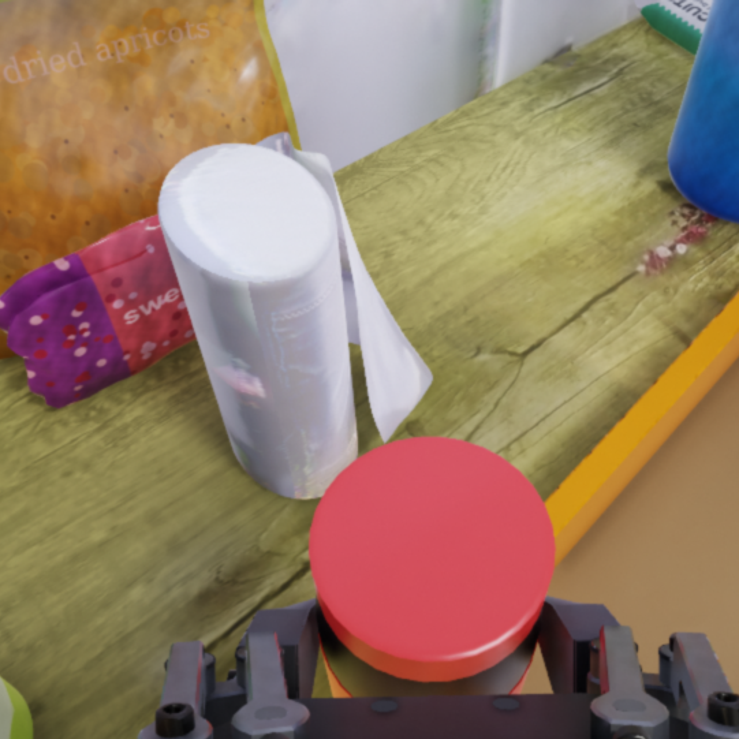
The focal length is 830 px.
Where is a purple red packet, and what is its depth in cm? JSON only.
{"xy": [81, 327], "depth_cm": 40.0}
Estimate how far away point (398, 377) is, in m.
0.393
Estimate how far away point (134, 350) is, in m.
0.437
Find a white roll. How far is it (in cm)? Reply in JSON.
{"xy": [287, 272], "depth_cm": 28.9}
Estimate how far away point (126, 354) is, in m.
0.435
